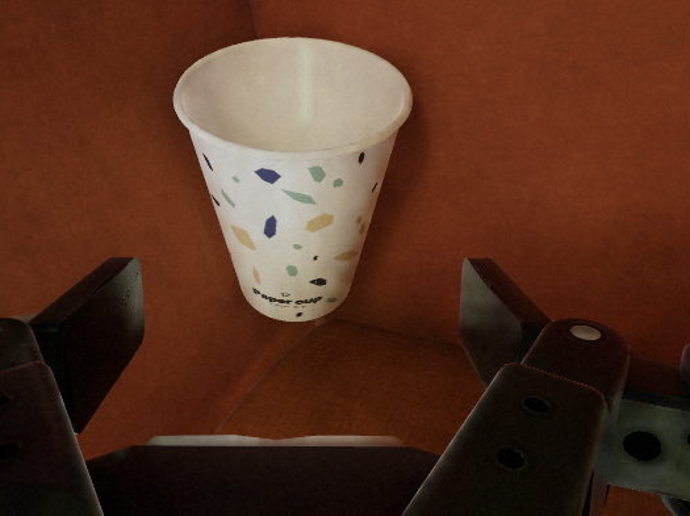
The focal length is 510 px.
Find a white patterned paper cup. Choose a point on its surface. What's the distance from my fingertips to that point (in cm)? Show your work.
Where the fingertips would meet: at (303, 279), depth ~ 13.4 cm
White patterned paper cup: at (284, 101), depth ~ 23.7 cm
Forward = object depth - fingertip depth = 23.7 - 13.4 = 10.3 cm
Right of the fingertips ~ -1.3 cm
Down from the fingertips ~ -6.7 cm
Total distance = sqrt(forward**2 + right**2 + down**2) = sqrt(10.3**2 + (-1.3)**2 + (-6.7)**2) = 12.4 cm
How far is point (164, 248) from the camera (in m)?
0.220
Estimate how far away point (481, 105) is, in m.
0.199
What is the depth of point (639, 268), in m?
0.196
